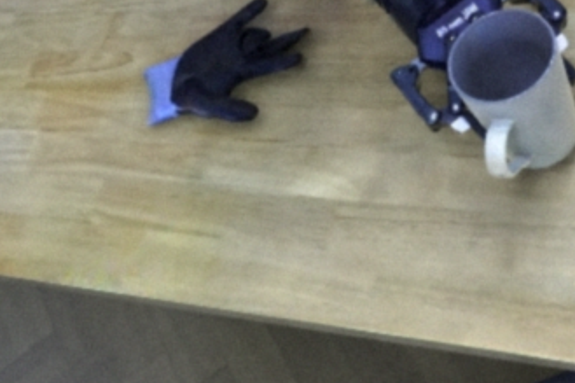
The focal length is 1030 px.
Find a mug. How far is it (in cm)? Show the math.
Location: (535, 105)
Edges: (467, 106), (566, 73)
Size in pixels = √((566 - 467)² + (106 - 73)²) = 104 px
Actual size ≈ 7.8 cm
Distance = focal length · actual size / size in pixels = 1030 · 7.8 / 104 = 77.2 cm
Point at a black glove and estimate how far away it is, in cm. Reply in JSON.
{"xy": [228, 49], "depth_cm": 106.4}
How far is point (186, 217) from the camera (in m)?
1.036
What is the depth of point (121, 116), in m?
1.121
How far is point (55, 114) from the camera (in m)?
1.165
